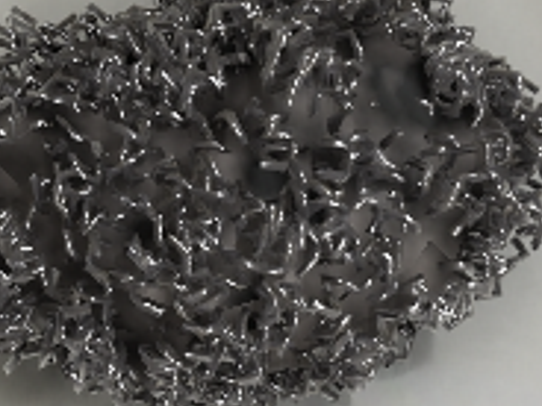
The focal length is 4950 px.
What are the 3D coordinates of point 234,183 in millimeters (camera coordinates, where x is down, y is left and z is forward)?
(-2, 4, 487)

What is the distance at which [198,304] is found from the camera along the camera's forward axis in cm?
48.4

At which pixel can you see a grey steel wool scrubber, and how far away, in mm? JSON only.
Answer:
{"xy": [340, 119], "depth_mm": 491}

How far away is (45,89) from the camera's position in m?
0.493

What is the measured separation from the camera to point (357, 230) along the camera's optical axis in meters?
0.490

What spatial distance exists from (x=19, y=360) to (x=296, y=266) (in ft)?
0.098

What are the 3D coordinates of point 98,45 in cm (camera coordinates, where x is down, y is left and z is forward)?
(-1.6, 1.7, 50.0)

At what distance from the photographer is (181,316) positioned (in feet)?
1.589

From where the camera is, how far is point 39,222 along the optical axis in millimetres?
487

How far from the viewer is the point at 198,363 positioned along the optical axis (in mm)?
487

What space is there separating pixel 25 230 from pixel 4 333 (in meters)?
0.012

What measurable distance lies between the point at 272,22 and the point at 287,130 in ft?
0.038

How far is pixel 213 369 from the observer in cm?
48.5

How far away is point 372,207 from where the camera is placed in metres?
0.490

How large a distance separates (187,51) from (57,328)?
3.2cm
